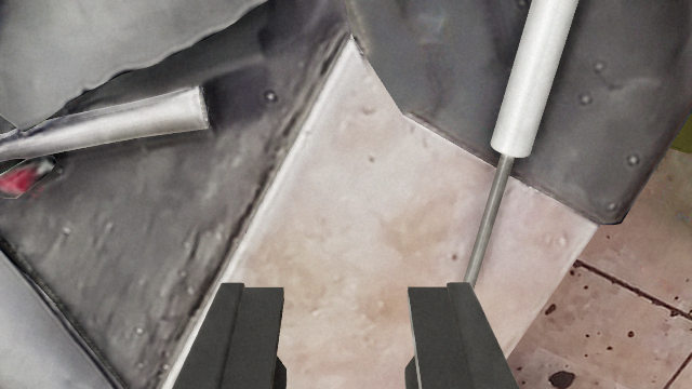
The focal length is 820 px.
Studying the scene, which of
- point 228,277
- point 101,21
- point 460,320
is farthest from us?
point 228,277

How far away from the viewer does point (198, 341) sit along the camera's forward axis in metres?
0.138

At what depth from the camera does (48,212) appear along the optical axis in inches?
10.16

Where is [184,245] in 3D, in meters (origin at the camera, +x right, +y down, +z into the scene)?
(-0.052, 0.017, 0.265)

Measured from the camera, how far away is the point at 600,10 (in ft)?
0.776

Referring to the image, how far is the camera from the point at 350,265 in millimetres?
267

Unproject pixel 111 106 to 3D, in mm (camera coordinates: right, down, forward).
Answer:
(-68, -26, 238)

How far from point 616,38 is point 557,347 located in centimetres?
134.1

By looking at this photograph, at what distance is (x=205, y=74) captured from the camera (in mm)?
243

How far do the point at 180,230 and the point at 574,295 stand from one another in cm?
129.6

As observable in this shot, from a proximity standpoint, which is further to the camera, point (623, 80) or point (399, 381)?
point (399, 381)

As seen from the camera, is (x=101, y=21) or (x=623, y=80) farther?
(x=623, y=80)

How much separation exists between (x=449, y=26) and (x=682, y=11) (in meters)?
0.067

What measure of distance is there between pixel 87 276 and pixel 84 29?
8.6 cm

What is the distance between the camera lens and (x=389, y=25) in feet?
0.773

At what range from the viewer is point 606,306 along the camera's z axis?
1474mm

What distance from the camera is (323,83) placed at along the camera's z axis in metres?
0.246

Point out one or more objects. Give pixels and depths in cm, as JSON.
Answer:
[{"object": "silver pin punch", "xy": [542, 66], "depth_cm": 22.9}, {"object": "silver metal rod", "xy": [34, 143], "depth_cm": 23.5}]
